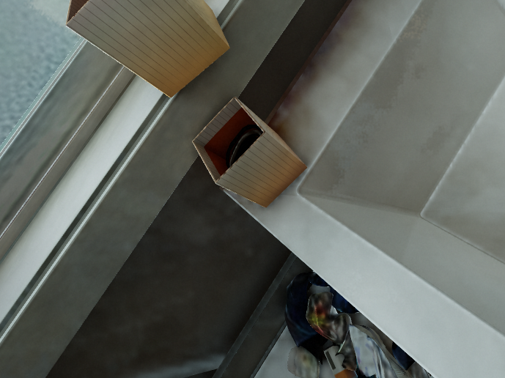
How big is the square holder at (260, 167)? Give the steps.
Actual size: about 10.4 cm
Edge pixels: (209, 122), (280, 193)
Apparent size = sqrt((280 - 209)^2 + (193 - 122)^2) = 100 px
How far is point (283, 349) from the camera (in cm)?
50.3
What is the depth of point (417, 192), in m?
0.353
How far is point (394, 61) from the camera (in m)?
0.324
